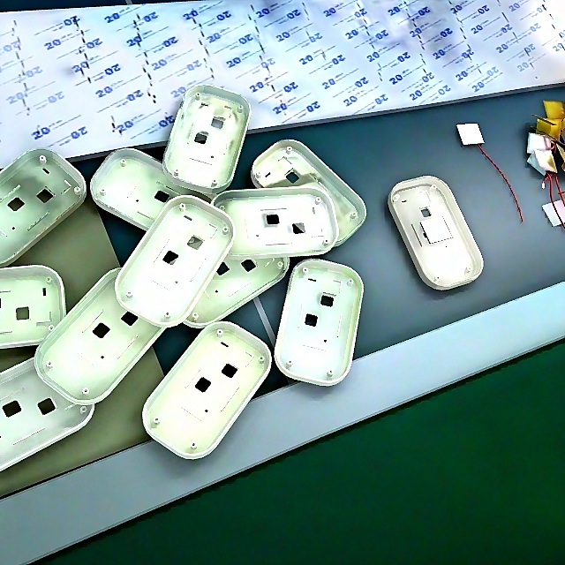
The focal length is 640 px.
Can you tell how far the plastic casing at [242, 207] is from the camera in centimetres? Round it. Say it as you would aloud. fifty centimetres
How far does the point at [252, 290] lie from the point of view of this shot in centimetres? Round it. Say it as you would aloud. forty-nine centimetres
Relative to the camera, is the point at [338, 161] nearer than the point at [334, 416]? nope
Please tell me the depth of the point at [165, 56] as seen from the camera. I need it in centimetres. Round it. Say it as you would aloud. fifty-four centimetres
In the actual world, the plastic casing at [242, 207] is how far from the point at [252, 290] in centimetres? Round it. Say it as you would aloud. six centimetres
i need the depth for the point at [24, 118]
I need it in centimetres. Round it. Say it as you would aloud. fifty centimetres
